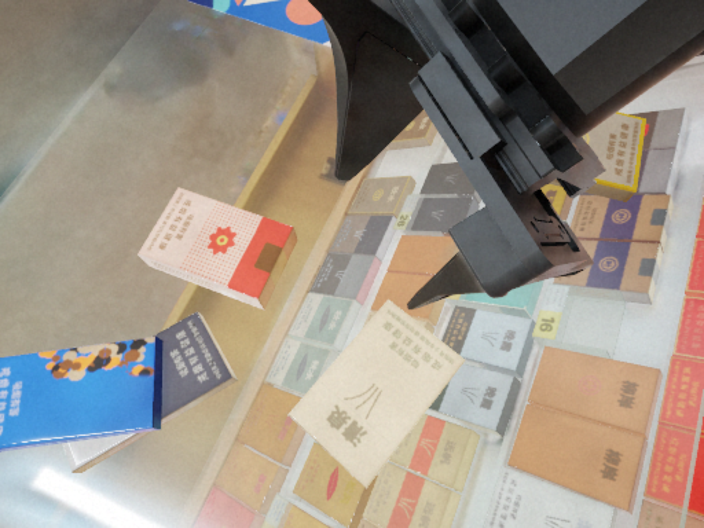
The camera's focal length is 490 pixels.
The beige cigarette pack at x=374, y=402 and the spot at x=422, y=300: distance, in cm? Just the number. -> 9.2
Estimate the distance that separates the spot at x=443, y=102 and the blue patterned cigarette pack at x=73, y=402. Answer in cm. Just the number. -> 25.9
Of the beige cigarette pack at x=374, y=402 and the spot at x=531, y=157, which sits deeper in the scene? -> beige cigarette pack at x=374, y=402
Distance, the dark blue pack at x=191, y=370 to the spot at x=33, y=421, in cm? Just the number. -> 8.6
Would you say the blue patterned cigarette pack at x=73, y=402 sits under 10 cm away from the camera? Yes or no? -> no
Is the dark blue pack at x=191, y=370 out past 52 cm from the camera? Yes or no? -> no
Who is nearer to the camera, the spot at x=197, y=237 or the spot at x=510, y=250? -> spot at x=510, y=250
